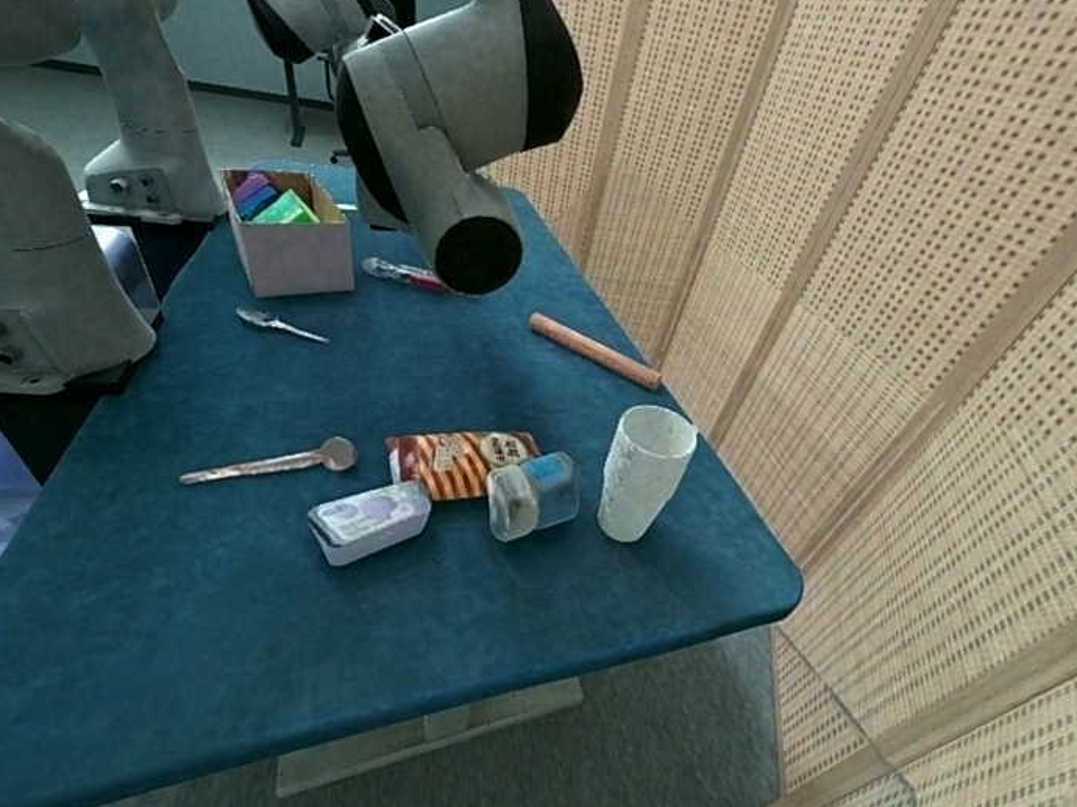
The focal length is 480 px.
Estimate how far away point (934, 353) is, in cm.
91.3
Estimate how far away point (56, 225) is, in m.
0.47
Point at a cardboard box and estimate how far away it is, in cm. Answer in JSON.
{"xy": [309, 267], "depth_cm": 76.2}
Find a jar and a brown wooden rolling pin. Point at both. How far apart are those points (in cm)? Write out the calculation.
Jar: pixel (562, 486), depth ≈ 47.0 cm
Brown wooden rolling pin: pixel (556, 330), depth ≈ 80.3 cm
Gap in the image plane ≈ 21.3 cm
Depth gap = 80.3 − 47.0 = 33.3 cm
Distance = √(gap in the image plane² + depth gap²) = √(21.3² + 33.3²) = 39.5 cm
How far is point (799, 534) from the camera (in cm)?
123.9
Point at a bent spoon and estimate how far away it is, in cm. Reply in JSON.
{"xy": [333, 456], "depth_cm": 52.8}
